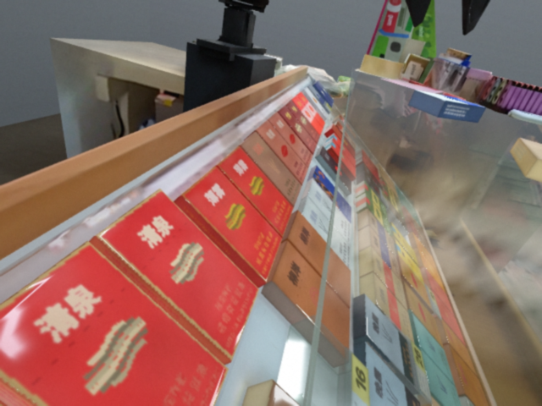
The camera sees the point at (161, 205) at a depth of 17.6 centimetres.
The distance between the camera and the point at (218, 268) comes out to 18.3 centimetres.
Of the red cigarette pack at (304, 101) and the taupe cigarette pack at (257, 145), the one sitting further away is the red cigarette pack.
